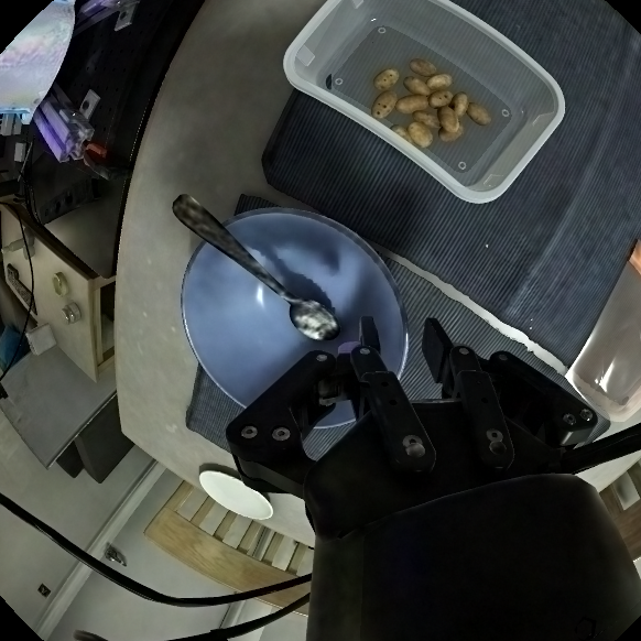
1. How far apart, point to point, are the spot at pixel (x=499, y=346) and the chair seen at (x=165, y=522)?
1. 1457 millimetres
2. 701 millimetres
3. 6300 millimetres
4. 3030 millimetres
2
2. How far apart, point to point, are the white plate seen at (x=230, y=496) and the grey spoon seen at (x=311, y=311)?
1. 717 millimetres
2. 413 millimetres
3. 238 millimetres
2
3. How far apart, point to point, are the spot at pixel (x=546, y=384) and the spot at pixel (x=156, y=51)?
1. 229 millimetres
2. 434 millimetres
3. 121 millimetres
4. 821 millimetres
2
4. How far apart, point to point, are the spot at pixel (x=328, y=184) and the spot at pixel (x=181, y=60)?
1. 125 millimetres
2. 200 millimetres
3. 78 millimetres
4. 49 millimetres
2
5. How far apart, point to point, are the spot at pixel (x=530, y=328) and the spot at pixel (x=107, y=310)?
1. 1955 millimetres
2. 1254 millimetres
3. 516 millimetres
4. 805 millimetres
1
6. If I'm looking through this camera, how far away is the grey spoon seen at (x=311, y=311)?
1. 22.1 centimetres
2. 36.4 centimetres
1
